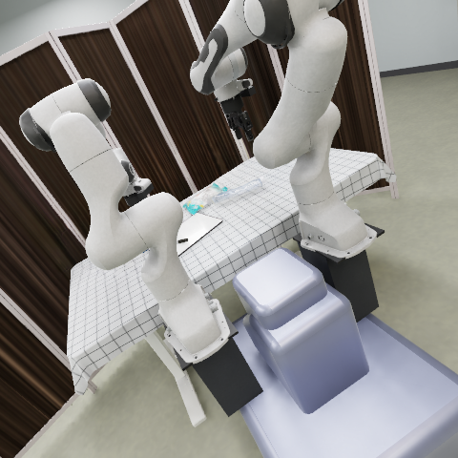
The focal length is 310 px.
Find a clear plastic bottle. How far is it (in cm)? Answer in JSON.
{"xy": [221, 196], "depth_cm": 146.7}
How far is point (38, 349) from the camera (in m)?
1.647
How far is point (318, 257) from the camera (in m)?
0.981
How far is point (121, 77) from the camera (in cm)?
177.8
